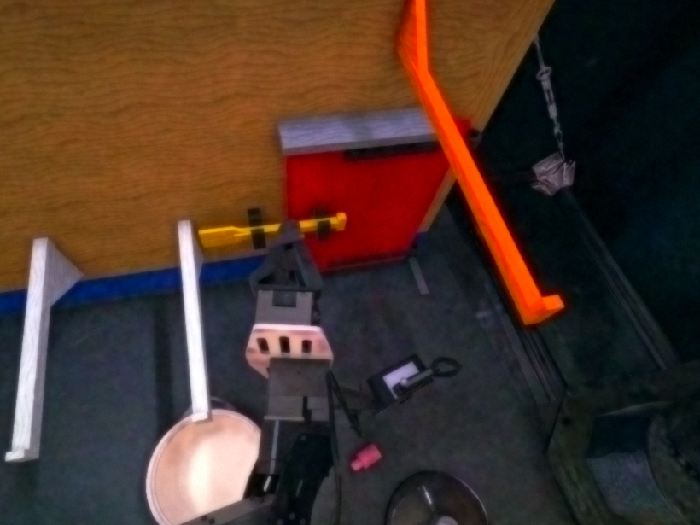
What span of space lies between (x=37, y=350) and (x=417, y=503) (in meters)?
0.385

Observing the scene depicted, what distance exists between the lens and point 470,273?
541 millimetres

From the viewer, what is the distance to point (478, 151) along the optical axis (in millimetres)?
567

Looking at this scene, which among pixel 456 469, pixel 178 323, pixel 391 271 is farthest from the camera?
pixel 391 271

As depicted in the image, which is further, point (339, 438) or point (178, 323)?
point (178, 323)

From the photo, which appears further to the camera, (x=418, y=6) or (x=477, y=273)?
(x=477, y=273)

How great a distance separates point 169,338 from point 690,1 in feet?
2.239

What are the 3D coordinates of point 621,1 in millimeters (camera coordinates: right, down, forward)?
(274, -256, 437)

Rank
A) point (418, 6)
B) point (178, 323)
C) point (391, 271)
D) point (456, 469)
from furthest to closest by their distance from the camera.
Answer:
point (391, 271) > point (178, 323) > point (456, 469) > point (418, 6)

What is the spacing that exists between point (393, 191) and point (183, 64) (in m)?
0.213

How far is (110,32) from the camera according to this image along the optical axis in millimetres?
216

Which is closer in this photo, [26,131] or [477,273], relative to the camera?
[26,131]

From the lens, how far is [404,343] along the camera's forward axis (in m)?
0.466

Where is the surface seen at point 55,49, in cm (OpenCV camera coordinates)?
(-16.8, -11.7, 21.4)

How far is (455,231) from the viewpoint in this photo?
579mm

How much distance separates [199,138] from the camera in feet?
0.940

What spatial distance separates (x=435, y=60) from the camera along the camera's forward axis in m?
0.292

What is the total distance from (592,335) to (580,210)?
0.677ft

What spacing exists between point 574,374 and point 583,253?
8.02 inches

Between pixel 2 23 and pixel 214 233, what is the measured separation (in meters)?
0.175

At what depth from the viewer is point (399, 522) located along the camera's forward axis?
345 millimetres

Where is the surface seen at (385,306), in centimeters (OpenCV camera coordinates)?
(4.6, 6.7, 49.2)

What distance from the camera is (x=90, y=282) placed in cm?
39.4
